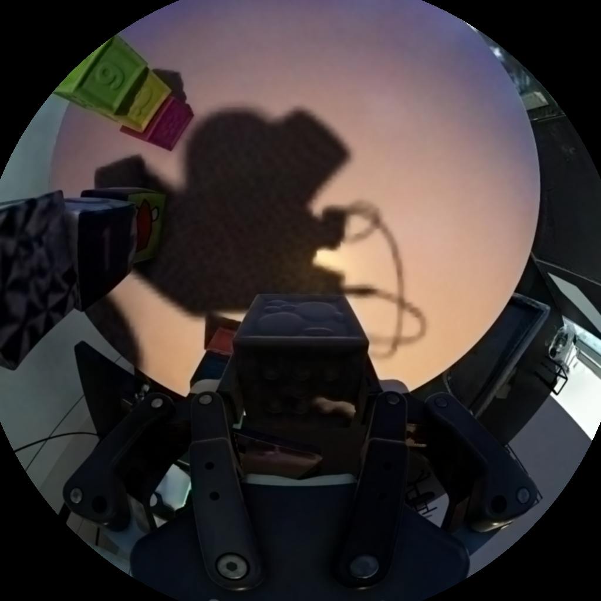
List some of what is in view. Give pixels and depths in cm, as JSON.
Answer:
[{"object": "pink block", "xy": [179, 115], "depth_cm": 16.1}, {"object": "grey block", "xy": [304, 361], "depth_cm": 8.8}, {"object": "dark cube", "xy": [102, 262], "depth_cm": 12.3}]

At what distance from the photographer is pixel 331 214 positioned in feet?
0.762

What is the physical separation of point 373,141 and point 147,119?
0.806 ft

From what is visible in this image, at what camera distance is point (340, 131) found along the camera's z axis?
0.197 metres

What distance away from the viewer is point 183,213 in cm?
22.6

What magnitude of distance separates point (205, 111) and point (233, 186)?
112 mm

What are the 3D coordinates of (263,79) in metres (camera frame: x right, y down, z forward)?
(-0.044, -0.261, 0.168)

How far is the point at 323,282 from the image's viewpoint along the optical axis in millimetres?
260

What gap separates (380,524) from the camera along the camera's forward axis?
0.028 meters

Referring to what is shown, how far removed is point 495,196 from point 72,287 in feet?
1.588

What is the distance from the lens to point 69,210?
0.081 meters

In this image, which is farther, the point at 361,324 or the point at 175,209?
the point at 361,324

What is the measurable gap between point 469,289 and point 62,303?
44.5cm

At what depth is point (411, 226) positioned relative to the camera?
23.7 cm

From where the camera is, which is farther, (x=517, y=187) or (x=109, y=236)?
(x=517, y=187)

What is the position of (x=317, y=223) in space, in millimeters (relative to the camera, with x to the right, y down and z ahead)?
(18, -85, 236)

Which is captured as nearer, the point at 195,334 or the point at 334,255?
the point at 334,255

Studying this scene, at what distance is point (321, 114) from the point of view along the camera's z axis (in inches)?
7.45
